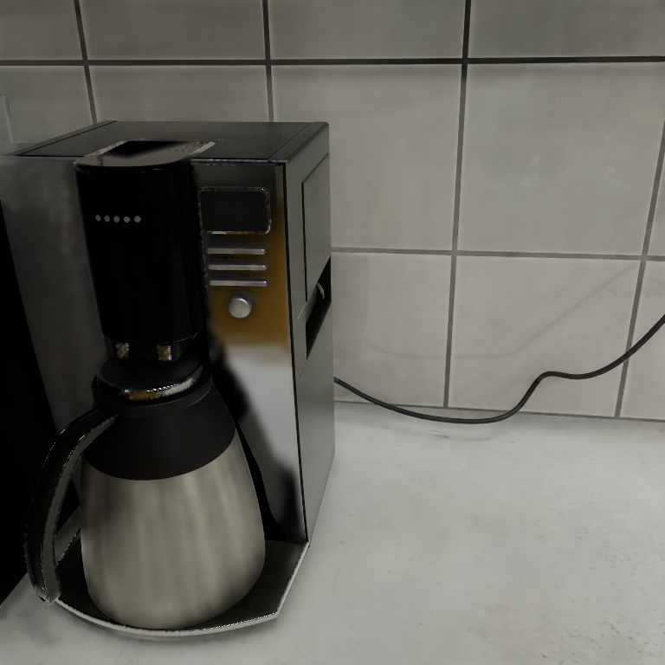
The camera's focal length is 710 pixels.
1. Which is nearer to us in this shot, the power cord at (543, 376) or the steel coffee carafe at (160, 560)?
the steel coffee carafe
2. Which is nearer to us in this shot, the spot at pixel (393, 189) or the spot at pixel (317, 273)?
the spot at pixel (317, 273)
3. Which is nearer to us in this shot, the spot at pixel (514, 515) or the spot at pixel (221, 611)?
the spot at pixel (221, 611)
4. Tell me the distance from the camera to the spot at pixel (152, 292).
49.4 cm
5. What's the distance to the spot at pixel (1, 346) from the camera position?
53.8 cm
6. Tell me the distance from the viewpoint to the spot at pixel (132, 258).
48.3 cm
